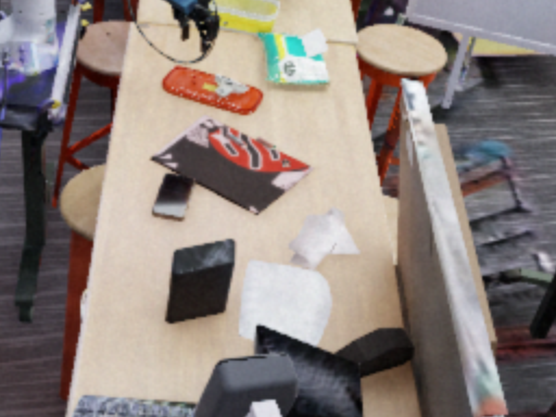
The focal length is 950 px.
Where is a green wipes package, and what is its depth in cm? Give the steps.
Position in the image: (287, 59)
Opposite edges: (265, 60), (323, 56)
Span in pixels = sqrt((323 - 265)**2 + (60 - 56)**2) = 58 px
Physical span ~ 15.0 cm
Distance from the camera = focal length * physical span / span in pixels = 950 * 15.0 / 58 = 245.7 cm
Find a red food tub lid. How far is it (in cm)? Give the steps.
Position in the image: (174, 85)
Opposite edges: (165, 76), (260, 104)
Span in pixels = sqrt((260 - 165)**2 + (104 - 76)**2) = 99 px
Physical span ~ 24.2 cm
Distance from the camera = focal length * physical span / span in pixels = 950 * 24.2 / 99 = 232.2 cm
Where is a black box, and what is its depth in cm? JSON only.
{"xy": [207, 270], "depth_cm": 164.4}
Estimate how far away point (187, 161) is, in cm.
206.4
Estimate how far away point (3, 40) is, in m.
2.508
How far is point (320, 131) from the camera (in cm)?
222.7
